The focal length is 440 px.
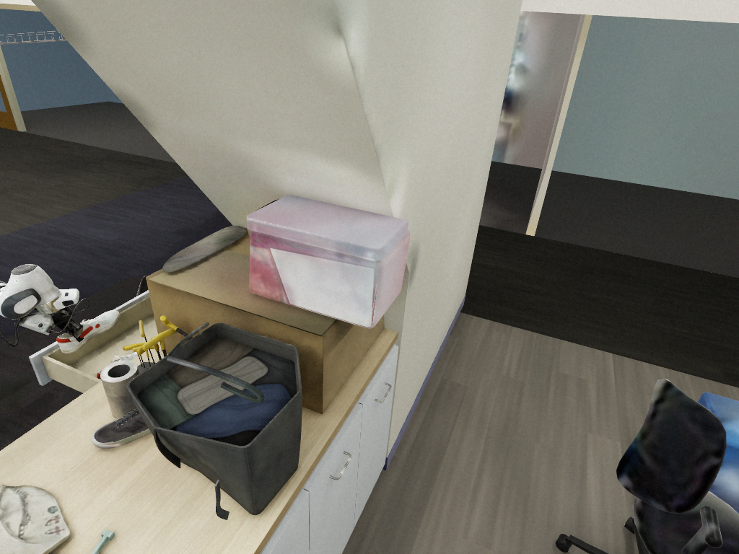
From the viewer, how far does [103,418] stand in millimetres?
1370

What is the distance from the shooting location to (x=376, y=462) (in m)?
2.007

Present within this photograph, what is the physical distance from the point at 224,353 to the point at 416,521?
1364 mm

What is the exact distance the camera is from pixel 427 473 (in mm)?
2281

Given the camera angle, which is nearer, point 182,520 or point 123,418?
point 182,520

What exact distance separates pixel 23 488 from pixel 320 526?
0.840m

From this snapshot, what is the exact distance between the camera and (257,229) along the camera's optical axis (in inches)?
50.27

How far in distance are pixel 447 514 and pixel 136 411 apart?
1509 millimetres

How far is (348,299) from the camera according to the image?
49.92 inches

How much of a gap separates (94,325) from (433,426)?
1.804 meters

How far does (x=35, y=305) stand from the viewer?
1.441 m

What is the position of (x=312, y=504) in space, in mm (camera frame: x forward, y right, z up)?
(1311, -169, -678)

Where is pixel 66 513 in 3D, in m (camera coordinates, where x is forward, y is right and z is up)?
(1.103, -0.760, -0.592)

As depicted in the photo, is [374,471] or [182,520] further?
[374,471]

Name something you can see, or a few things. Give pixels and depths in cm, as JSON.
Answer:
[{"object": "dark grey fabric tote bag", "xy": [247, 418], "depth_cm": 109.0}, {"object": "dark grey shoe", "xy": [105, 436], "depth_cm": 126.8}, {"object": "pink white storage bin", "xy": [351, 291], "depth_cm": 125.0}, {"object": "white shoe", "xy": [88, 332], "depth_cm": 168.2}, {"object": "flat grey slab", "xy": [201, 246], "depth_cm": 169.3}]

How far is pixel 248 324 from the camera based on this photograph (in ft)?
4.559

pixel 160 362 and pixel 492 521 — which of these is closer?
pixel 160 362

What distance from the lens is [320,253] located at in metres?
1.231
